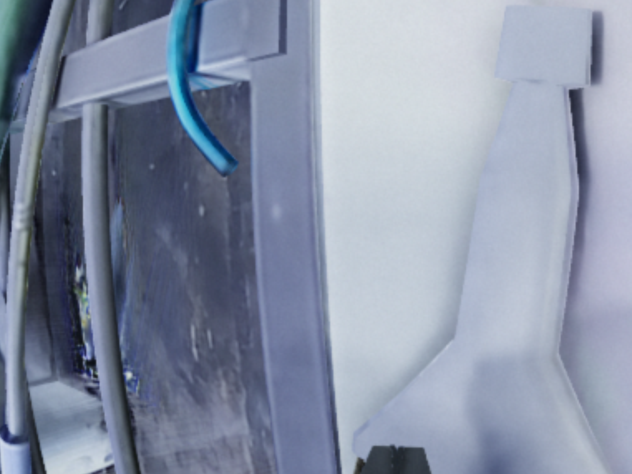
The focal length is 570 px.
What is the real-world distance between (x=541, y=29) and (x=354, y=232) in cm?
7.4

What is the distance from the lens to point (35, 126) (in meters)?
0.247

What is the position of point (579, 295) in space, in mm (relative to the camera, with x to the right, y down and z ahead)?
(60, 15, 121)

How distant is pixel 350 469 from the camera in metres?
0.164

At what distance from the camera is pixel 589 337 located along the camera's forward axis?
0.120 metres

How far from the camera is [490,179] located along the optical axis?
11.8cm

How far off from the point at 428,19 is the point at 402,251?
6.1cm

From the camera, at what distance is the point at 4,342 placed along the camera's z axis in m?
0.306

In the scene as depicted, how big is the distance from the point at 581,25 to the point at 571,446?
94mm

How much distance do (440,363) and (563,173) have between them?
0.053m

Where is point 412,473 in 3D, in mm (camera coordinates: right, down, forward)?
(15, 40, 90)

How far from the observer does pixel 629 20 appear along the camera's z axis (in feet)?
0.353

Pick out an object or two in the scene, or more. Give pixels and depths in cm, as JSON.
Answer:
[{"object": "brush", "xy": [488, 436], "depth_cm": 12.5}, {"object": "green flat mop", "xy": [7, 25], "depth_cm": 23.5}]

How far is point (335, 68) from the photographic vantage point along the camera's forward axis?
0.156m

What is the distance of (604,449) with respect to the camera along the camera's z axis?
120mm
